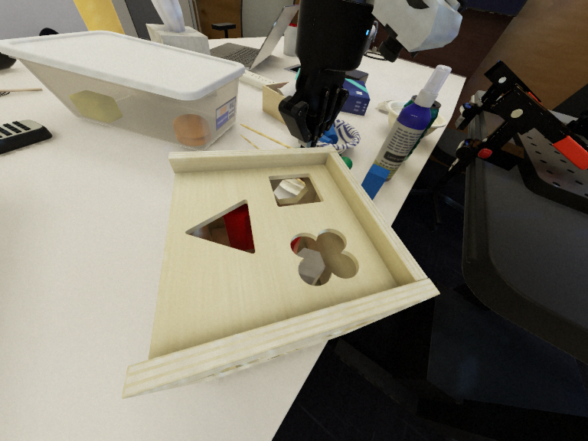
How far does the blue spray bottle located at (406, 125) sit from pixel (416, 301), in inches? Just the number. -> 12.1
For this image, determine the depth of the blue rectangular block located at (374, 181). Give it in inches. Just the number. -> 11.7
Find the depth of the wooden box located at (184, 366). Give it in inches. Just the number. -> 2.5
